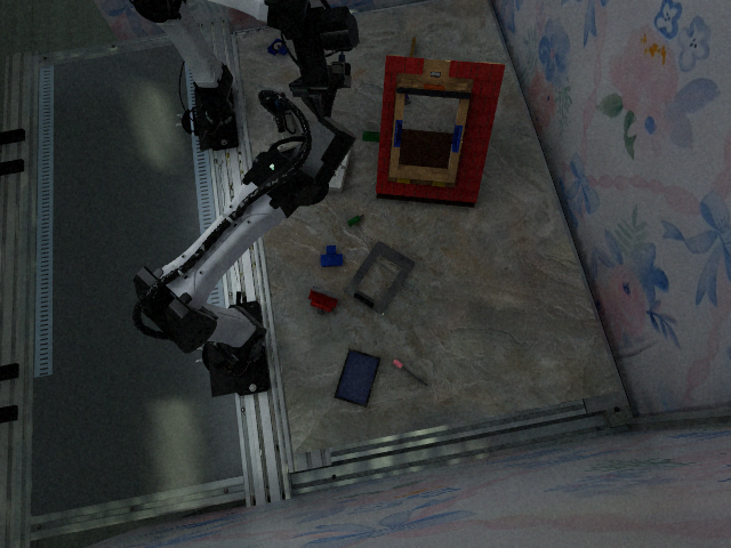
distance camera to the pane at (361, 363) (mm): 1090
the spot at (398, 287) to the pane at (361, 363) straight line (mm): 189
the spot at (473, 493) depth estimate (mm): 530
depth to the spot at (625, 103) (mm): 950
estimated depth of the spot at (344, 185) (mm): 1229
straight-line distance the spot at (541, 208) to the spot at (238, 162) (mm): 738
the spot at (625, 103) distance from the spot at (473, 493) (mm): 777
depth of the spot at (326, 120) (mm): 728
